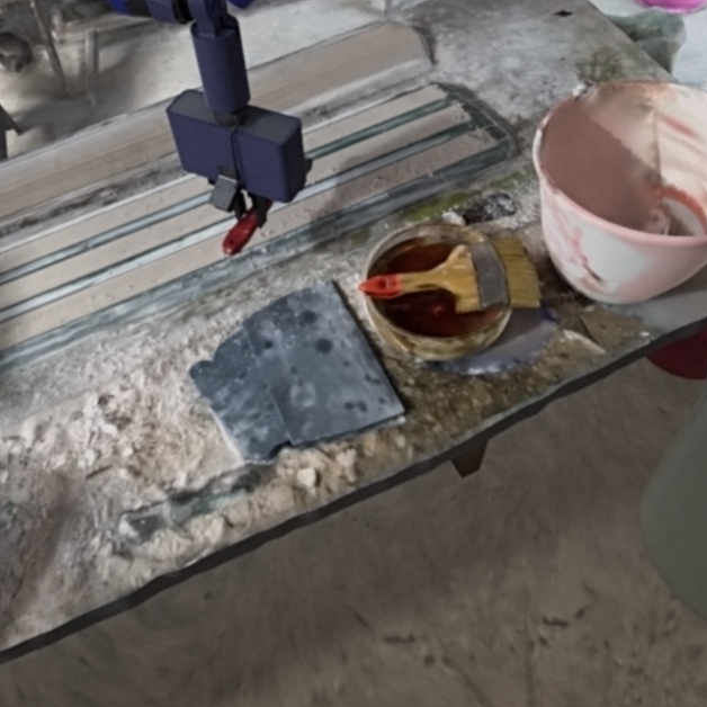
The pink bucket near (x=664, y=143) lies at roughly 809 mm from the camera.
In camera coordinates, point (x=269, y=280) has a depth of 866 mm.
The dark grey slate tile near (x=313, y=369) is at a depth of 785 mm.
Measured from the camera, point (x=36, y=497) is 722 mm away.
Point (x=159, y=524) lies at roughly 698 mm from the camera.
